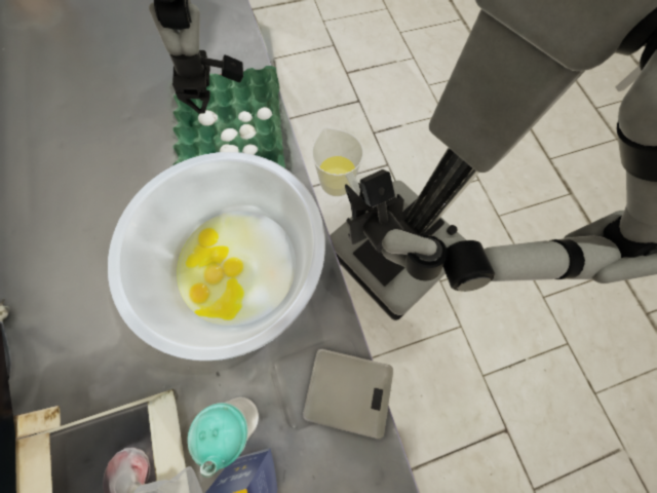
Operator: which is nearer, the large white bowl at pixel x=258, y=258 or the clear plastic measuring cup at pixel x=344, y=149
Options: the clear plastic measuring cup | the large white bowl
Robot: the clear plastic measuring cup
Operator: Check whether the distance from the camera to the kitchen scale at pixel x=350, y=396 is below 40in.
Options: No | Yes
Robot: Yes
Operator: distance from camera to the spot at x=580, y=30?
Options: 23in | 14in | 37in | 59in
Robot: 14in
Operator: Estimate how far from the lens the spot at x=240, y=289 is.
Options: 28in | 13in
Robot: 28in
